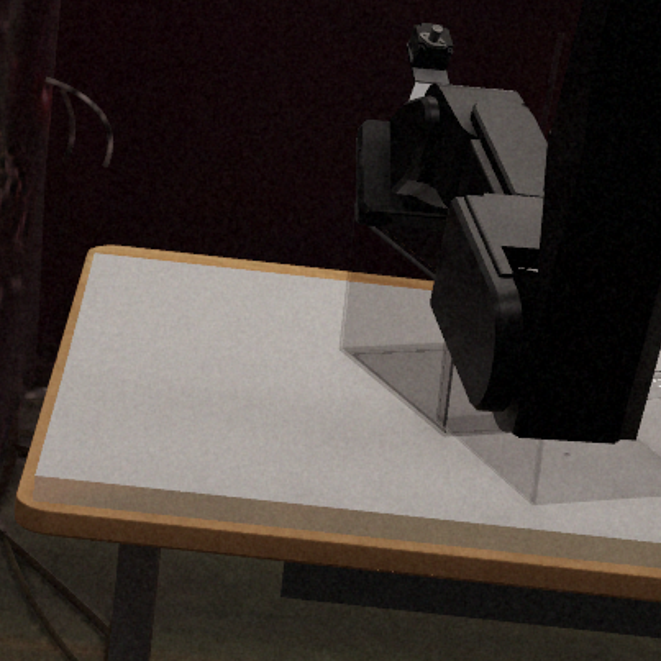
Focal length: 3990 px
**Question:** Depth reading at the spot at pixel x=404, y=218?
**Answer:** About 2.77 metres from the camera.

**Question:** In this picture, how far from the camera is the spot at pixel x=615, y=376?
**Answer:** It's roughly 2.39 metres from the lens.

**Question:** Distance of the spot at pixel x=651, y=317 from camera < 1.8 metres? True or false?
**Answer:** false

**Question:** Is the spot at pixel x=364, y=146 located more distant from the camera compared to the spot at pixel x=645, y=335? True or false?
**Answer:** true

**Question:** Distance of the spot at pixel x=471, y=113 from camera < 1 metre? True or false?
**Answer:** false

